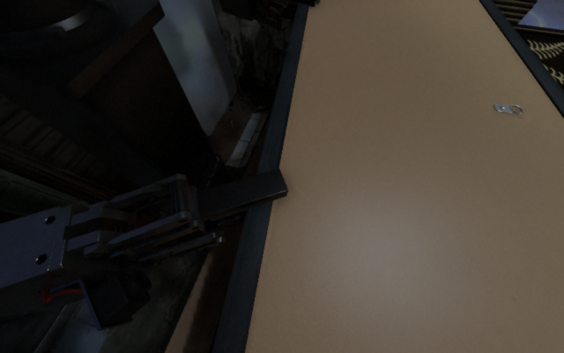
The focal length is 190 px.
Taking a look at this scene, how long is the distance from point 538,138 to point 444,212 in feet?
0.445

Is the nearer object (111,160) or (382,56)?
(382,56)

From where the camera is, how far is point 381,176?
0.544 feet

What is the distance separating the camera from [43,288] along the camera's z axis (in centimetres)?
11.7

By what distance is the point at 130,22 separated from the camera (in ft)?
0.704

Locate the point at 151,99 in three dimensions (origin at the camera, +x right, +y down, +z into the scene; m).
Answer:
(-0.184, -0.109, 0.272)

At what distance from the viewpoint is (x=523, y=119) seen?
19.3 centimetres

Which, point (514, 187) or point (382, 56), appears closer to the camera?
point (514, 187)

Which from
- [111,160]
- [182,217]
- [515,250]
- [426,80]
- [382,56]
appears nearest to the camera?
[182,217]

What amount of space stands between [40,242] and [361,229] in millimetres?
200

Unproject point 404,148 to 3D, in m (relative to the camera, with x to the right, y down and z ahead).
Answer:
(0.114, -0.026, 0.179)

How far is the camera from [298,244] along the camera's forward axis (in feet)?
0.461

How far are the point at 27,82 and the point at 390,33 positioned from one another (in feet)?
1.336

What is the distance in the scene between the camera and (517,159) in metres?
0.171

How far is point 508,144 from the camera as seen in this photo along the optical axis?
0.588 feet

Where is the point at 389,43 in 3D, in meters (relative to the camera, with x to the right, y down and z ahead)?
(0.145, -0.179, 0.261)

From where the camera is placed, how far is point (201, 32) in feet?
3.964

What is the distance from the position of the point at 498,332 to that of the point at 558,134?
0.656 feet

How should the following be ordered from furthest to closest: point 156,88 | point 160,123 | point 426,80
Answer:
point 160,123 > point 156,88 > point 426,80

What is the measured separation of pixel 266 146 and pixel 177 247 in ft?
0.375

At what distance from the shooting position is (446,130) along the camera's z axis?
0.188m

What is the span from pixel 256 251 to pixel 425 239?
0.403ft

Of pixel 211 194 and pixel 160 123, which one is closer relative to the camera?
pixel 211 194
